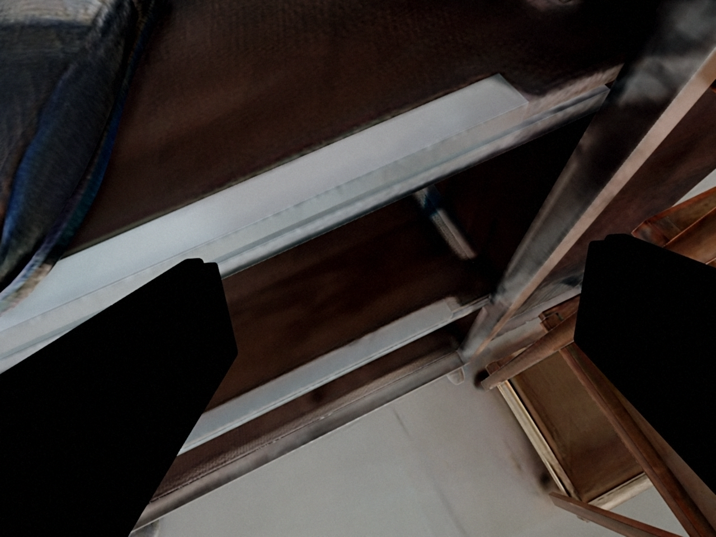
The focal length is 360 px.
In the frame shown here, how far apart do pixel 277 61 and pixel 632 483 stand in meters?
0.850

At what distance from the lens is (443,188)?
494mm

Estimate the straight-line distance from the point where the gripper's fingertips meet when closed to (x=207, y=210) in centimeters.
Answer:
11.9

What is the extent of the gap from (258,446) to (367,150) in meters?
0.684

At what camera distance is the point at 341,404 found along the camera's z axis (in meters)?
0.705

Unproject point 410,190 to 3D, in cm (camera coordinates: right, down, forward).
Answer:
(2.6, -4.0, 18.3)

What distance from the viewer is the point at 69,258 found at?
15.8cm

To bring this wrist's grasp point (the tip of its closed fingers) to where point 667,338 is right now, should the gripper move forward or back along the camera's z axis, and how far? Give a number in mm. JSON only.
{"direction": "back", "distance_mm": 24}

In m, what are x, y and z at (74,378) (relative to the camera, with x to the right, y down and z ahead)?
(-0.031, 0.012, 0.039)

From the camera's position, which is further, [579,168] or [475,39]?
[579,168]

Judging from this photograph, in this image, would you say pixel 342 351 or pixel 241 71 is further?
pixel 342 351

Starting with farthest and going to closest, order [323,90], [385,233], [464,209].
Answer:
[385,233]
[464,209]
[323,90]

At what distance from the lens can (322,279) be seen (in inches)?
18.73

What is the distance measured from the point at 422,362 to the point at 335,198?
2.014 feet

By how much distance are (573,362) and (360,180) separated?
0.405 meters

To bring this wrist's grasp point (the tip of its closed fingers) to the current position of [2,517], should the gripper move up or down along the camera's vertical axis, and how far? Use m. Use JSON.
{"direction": "down", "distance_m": 0.016}

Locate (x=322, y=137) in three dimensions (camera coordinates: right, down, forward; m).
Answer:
(-0.017, -0.063, 0.173)

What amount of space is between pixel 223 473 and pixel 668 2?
0.821m

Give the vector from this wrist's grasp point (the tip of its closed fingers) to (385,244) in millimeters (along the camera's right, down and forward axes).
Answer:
(28, -39, 412)

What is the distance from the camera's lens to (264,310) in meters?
0.466

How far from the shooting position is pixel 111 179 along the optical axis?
17.7 cm

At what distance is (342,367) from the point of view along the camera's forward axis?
16.63 inches

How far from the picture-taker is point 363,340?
0.433 m

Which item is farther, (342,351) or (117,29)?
(342,351)

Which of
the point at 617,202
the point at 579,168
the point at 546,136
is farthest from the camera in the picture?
the point at 617,202

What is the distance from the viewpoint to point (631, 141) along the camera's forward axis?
188 mm
